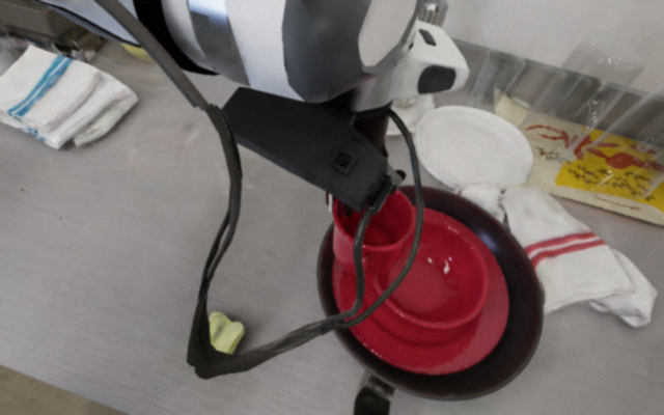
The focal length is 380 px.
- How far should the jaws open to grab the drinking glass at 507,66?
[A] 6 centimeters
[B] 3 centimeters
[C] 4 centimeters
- A
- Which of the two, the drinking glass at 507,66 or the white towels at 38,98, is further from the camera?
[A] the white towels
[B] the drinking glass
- B
